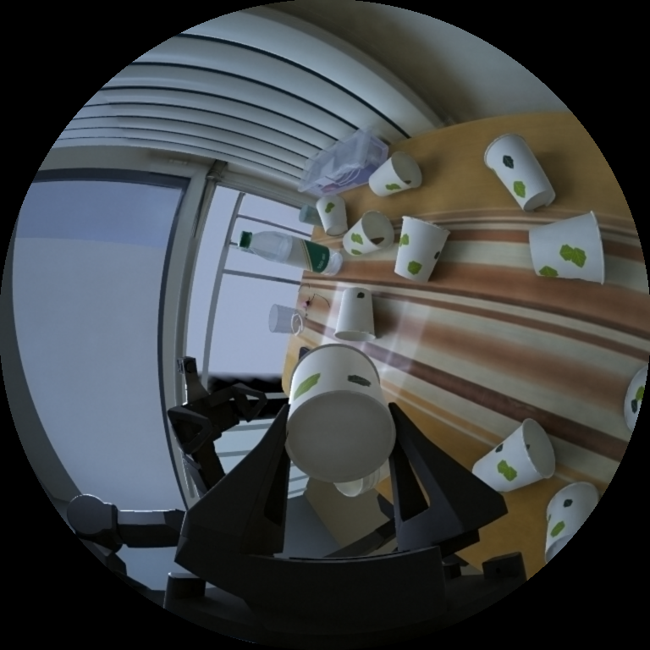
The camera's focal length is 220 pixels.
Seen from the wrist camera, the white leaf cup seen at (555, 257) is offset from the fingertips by 21.2 cm right.
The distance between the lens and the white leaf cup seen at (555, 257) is 12.6 cm.
